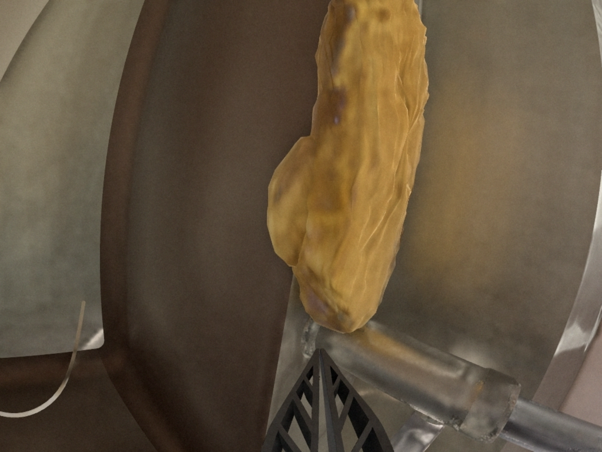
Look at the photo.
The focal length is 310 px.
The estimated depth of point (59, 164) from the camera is 221 mm.
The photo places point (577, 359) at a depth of 112 mm.
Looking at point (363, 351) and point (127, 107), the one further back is point (127, 107).
